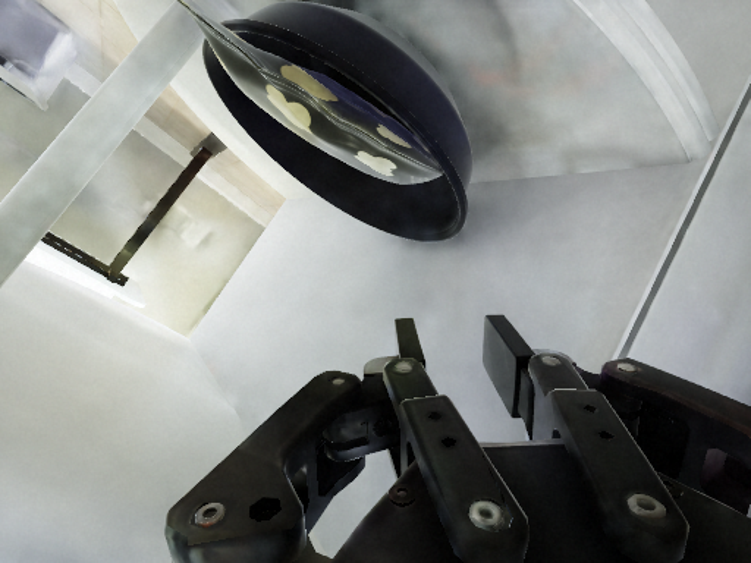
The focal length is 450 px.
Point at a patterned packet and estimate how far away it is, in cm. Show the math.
Pixel: (390, 156)
Endpoints: (207, 41), (432, 179)
Size in the image = √((432 - 207)² + (179 - 41)²) = 264 px
Real size ≈ 10.1 cm
Depth = focal length · real size / size in the image = 450 · 10.1 / 264 = 17.2 cm
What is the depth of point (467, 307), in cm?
25.5
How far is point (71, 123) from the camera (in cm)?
29.8
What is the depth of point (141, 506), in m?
0.169
